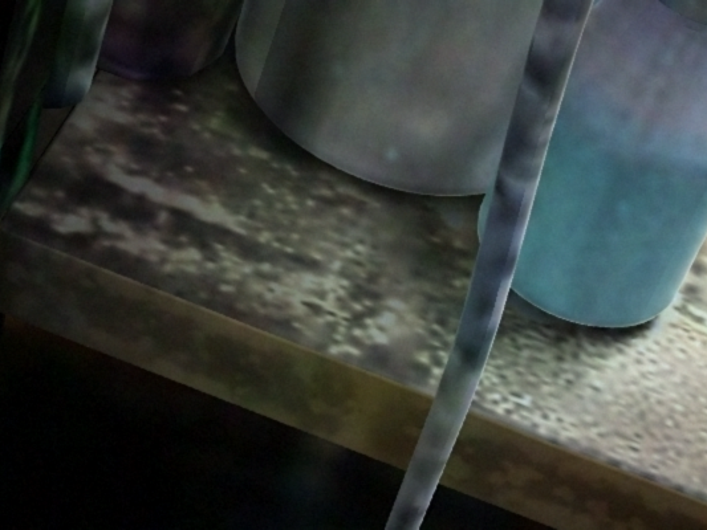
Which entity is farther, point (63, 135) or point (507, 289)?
point (63, 135)

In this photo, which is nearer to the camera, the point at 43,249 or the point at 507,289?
the point at 507,289

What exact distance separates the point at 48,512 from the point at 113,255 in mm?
91

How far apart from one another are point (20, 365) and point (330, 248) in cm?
7.1

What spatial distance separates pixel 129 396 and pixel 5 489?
43 millimetres

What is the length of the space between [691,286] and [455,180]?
0.052 meters

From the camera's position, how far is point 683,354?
1.266ft

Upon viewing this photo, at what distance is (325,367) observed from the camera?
14.16 inches

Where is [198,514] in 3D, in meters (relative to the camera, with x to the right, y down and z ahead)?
(-0.032, 0.051, 0.421)

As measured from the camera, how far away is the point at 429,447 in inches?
12.07

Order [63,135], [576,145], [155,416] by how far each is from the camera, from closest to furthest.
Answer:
[576,145] < [63,135] < [155,416]

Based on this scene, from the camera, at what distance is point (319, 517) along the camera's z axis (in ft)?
1.357

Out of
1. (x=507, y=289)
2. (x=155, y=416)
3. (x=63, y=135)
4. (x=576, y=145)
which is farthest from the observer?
(x=155, y=416)

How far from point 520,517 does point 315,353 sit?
6.7 centimetres

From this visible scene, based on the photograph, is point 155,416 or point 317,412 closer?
point 317,412

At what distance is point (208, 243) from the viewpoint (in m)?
0.371

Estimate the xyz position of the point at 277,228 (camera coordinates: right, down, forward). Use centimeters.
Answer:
(-1.4, -0.7, 38.0)

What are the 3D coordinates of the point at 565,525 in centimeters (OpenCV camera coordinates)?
(3.8, 4.7, 36.8)

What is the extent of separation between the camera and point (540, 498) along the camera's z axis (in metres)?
0.366

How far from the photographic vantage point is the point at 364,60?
377 mm

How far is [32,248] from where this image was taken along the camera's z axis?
14.14 inches

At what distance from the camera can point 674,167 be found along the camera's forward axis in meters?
0.354
